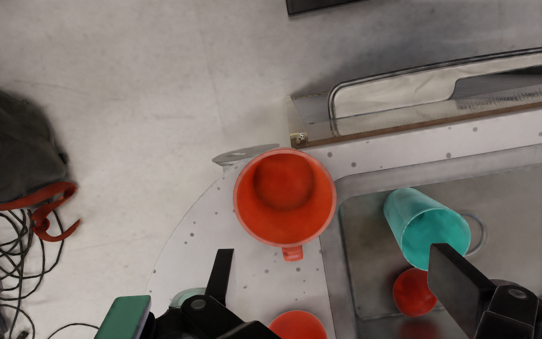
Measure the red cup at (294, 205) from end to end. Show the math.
Physical size ≈ 5.8 cm
Endpoints: (244, 167), (325, 228)
Apparent size = sqrt((325 - 244)^2 + (228 - 167)^2) = 101 px
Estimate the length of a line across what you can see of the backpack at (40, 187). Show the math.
Physical size ≈ 28.3 cm
Endpoints: (40, 114), (40, 238)
Apparent size = 238 - 114 = 124 px
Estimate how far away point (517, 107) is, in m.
0.237
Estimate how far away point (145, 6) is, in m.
0.740
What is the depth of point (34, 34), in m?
0.760
